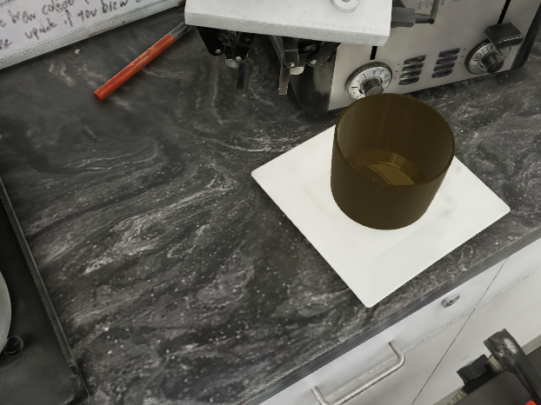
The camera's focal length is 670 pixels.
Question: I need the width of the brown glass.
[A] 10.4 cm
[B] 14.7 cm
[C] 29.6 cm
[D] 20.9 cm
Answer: [A] 10.4 cm

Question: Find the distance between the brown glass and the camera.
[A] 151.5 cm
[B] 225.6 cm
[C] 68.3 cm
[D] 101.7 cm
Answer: [C] 68.3 cm

